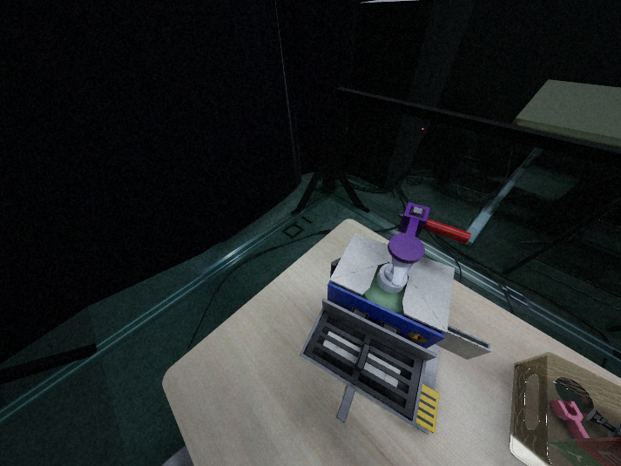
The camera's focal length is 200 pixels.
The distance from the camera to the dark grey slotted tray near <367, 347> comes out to 9.3 inches.
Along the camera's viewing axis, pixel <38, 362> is 33.4 inches out.
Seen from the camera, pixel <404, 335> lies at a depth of 10.4 inches.
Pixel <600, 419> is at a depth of 11.6 inches.
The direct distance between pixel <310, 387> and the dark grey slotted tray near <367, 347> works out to 8.4 inches.
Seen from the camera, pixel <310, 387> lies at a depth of 14.6 inches.
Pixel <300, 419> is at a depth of 13.4 inches.
